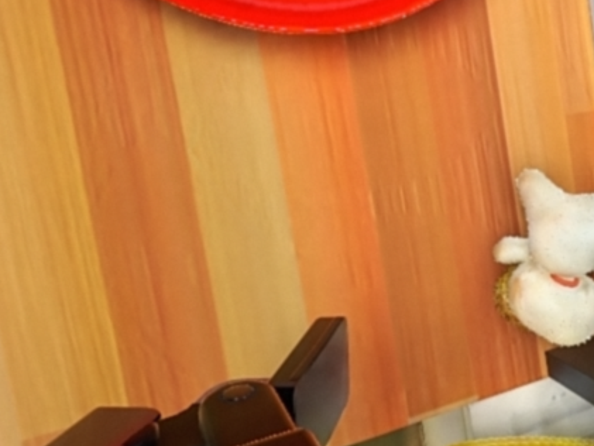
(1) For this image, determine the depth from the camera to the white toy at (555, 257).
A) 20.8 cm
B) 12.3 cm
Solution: A) 20.8 cm
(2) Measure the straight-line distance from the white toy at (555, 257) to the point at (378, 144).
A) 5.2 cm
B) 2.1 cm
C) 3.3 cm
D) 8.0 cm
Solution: D) 8.0 cm
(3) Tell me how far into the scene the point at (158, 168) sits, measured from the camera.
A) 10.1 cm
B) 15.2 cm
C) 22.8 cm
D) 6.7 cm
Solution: C) 22.8 cm
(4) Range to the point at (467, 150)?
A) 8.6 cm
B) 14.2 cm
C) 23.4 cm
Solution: C) 23.4 cm
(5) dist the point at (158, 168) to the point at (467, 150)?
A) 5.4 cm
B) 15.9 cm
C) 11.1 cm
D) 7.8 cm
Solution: C) 11.1 cm
